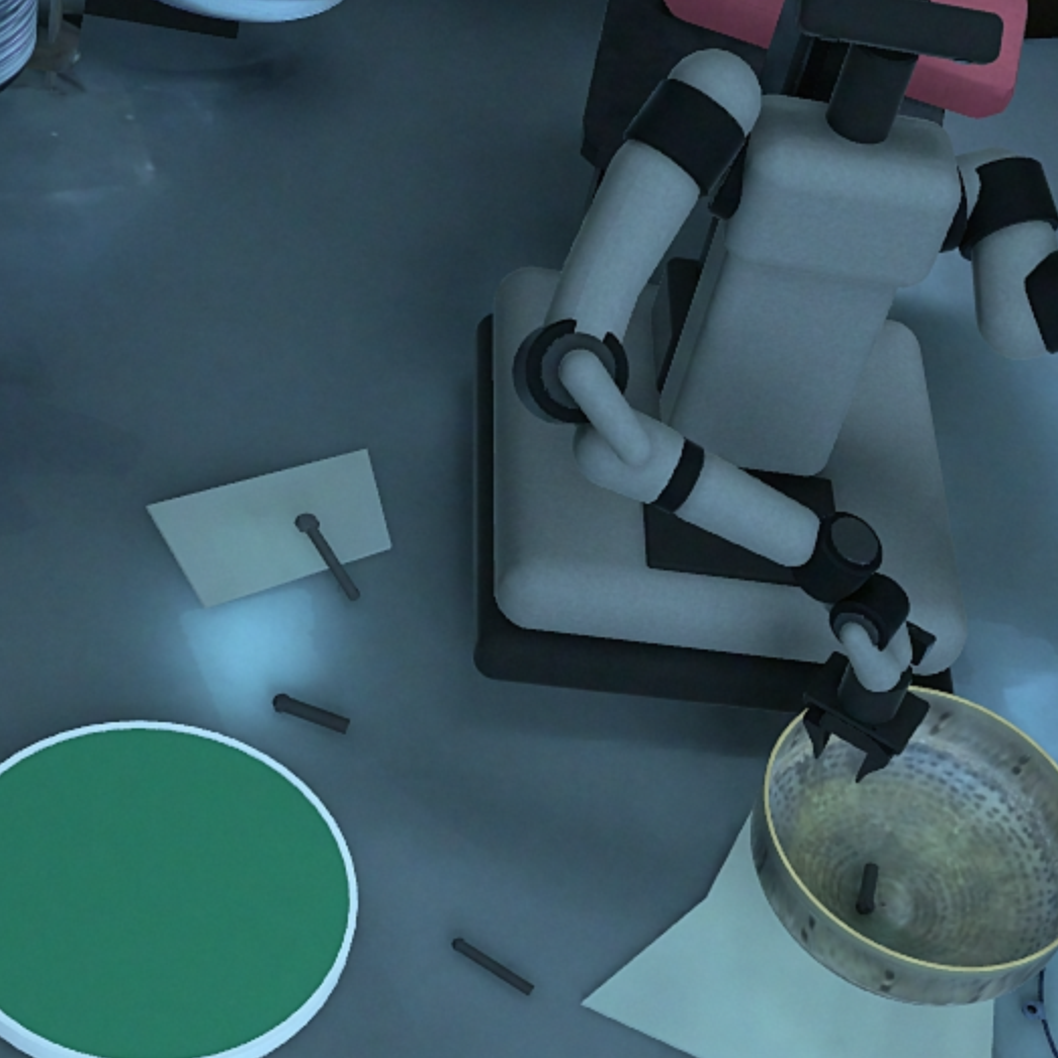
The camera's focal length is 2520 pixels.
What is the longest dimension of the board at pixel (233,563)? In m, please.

About 0.2 meters

